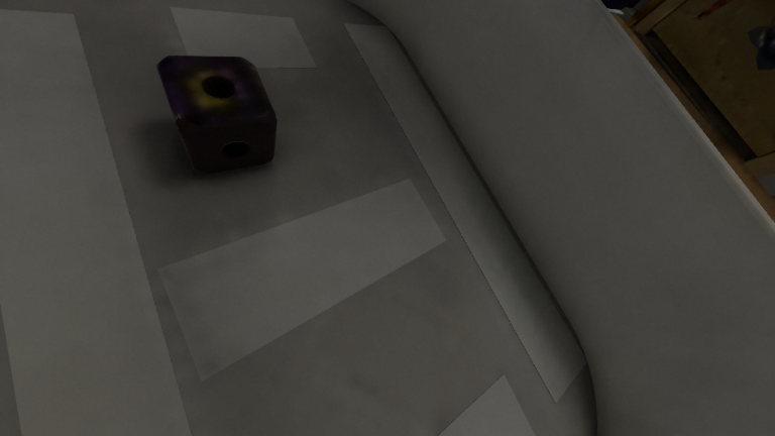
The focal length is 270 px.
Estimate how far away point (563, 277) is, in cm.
17.8
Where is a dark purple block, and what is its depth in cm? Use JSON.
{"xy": [221, 108], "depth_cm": 10.5}
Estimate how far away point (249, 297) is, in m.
0.115
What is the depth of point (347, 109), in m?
0.178
